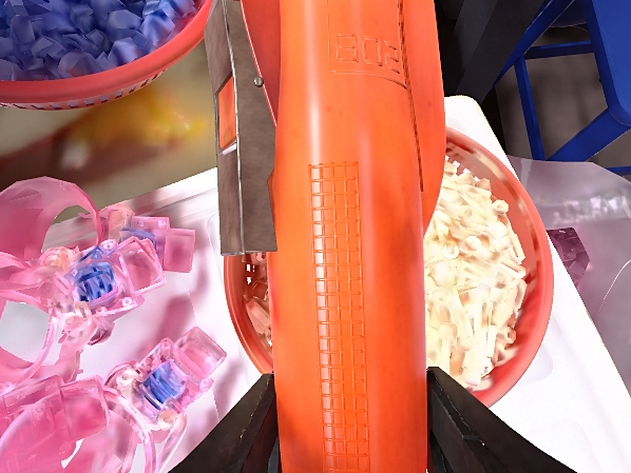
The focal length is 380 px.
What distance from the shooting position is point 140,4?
23.3 centimetres

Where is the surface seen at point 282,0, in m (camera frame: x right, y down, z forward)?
(-0.007, -0.051, 0.081)

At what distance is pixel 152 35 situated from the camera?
0.21 meters

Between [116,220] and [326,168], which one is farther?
[116,220]

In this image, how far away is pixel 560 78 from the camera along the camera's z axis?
91.0 centimetres

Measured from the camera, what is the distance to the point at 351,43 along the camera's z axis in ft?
0.25

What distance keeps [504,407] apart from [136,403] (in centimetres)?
17.1

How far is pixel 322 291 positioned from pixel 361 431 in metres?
0.03

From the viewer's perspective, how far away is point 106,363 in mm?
208

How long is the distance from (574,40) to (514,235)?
3.463 feet

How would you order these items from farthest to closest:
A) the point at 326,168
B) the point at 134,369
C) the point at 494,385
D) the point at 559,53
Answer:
the point at 559,53, the point at 134,369, the point at 494,385, the point at 326,168

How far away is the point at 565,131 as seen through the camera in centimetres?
88.3

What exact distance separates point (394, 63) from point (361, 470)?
3.15 inches

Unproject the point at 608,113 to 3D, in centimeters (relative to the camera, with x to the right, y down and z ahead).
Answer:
(39.5, -16.7, 51.0)

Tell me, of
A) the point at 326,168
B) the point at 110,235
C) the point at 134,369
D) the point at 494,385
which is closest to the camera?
the point at 326,168

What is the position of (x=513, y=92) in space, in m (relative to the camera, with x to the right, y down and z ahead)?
(0.478, -0.350, 0.914)

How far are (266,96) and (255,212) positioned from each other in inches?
0.97

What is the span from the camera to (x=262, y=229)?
7.8 centimetres

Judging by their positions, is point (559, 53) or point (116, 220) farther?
point (559, 53)

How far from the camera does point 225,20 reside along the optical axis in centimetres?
7.9

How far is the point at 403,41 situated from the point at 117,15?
0.20m

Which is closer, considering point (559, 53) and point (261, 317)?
point (261, 317)

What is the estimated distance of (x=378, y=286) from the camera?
72mm
